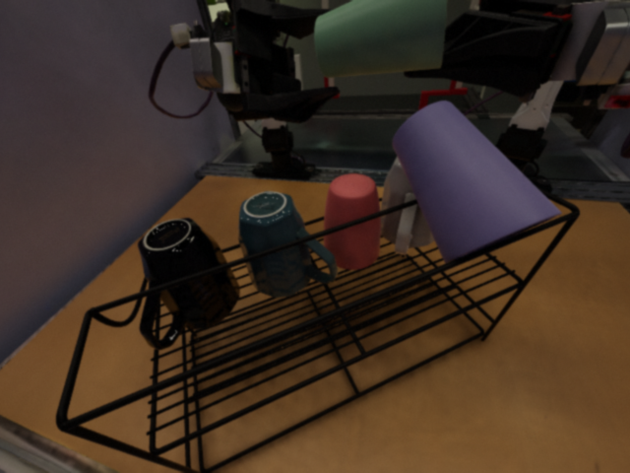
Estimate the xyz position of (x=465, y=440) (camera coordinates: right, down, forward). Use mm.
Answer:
(180, 246, 329)

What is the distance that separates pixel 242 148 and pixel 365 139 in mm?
476

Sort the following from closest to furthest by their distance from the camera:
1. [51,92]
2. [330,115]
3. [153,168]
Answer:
[51,92] < [153,168] < [330,115]

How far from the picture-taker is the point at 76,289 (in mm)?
568

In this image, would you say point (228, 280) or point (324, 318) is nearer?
point (324, 318)

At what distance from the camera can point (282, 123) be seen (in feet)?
2.334

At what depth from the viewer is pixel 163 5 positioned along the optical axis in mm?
704

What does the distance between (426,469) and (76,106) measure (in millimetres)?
853

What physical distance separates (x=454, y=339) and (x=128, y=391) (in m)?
0.505

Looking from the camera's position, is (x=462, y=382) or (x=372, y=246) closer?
(x=372, y=246)

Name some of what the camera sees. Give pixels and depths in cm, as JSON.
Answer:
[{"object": "purple cup", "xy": [429, 149], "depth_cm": 23.0}, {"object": "black dish rack", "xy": [296, 330], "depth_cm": 18.4}]

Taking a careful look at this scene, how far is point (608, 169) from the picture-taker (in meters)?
0.733

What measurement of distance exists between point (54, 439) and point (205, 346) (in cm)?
21.7

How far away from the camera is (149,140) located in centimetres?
70.6

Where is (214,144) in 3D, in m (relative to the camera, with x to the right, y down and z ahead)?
(-0.385, -0.348, 0.980)

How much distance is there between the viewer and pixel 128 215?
2.200 ft

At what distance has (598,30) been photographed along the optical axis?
0.697ft

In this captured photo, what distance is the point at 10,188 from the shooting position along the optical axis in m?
0.443
